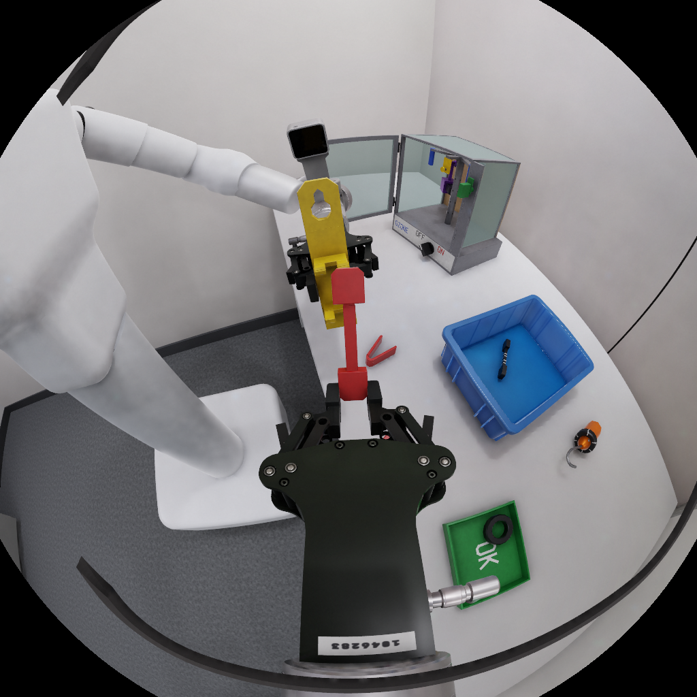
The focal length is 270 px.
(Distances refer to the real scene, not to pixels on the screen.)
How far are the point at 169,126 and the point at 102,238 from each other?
50.9 cm

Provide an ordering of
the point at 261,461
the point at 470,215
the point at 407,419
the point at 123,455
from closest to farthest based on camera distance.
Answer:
the point at 407,419 → the point at 470,215 → the point at 261,461 → the point at 123,455

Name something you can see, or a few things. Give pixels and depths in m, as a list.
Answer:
- cabinet (447, 240): 0.545 m
- blue box (505, 407): 0.371 m
- black ring (491, 520): 0.266 m
- red dumbbell-shaped bar (341, 282): 0.146 m

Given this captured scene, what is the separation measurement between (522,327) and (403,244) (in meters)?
0.33

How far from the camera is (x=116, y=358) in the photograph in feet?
0.95

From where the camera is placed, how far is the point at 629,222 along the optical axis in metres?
0.29

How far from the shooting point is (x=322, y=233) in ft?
0.65

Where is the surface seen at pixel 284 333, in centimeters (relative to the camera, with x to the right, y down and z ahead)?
(-33.6, -7.6, 140.0)

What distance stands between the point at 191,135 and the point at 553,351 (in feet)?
3.75

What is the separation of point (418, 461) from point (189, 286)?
125.0cm

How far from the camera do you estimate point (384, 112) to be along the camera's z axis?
0.72 m

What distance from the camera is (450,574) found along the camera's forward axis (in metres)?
0.24

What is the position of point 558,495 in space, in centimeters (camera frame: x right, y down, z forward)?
(31.6, 22.1, 28.4)

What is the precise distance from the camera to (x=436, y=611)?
0.21 metres

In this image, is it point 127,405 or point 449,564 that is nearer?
point 449,564

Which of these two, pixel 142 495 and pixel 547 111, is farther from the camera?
pixel 142 495

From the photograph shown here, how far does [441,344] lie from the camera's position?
444 millimetres

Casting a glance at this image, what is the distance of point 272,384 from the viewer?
1230 mm
